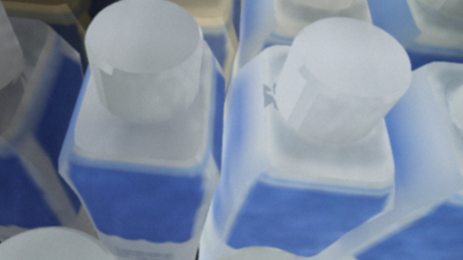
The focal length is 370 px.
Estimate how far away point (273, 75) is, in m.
0.11
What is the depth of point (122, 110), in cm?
9.2
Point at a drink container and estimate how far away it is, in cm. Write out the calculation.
Position in the image: (141, 161)
Opposite edges: (70, 120), (222, 153)
Size in the image = sqrt((222 - 70)^2 + (153 - 120)^2) = 156 px
Physical size: about 4.3 cm
Depth = focal length * physical size / size in the image = 370 * 4.3 / 156 = 10.2 cm
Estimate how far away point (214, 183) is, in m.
0.10
